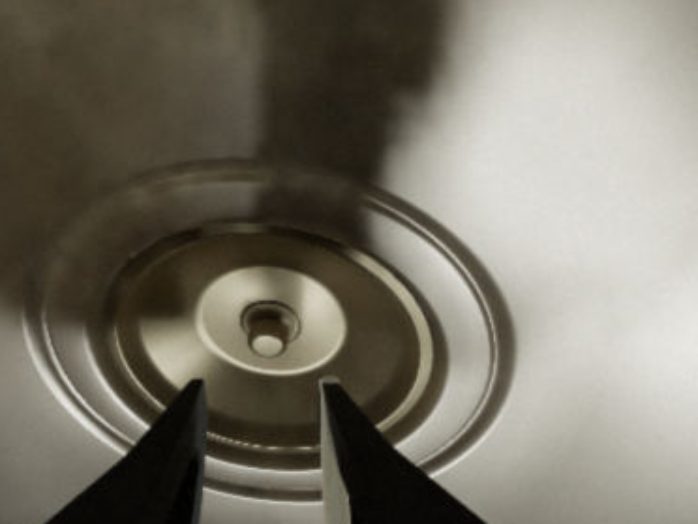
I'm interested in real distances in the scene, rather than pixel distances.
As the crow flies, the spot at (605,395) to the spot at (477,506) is 2.1 in.
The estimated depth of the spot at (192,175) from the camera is 3.1 in.
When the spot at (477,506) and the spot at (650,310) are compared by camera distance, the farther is the spot at (477,506).
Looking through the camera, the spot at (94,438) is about 4.8 in away.
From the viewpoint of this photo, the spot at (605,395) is 4.1 in away.
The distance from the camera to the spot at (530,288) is 3.5 in.
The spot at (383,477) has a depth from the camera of 2.7 in.
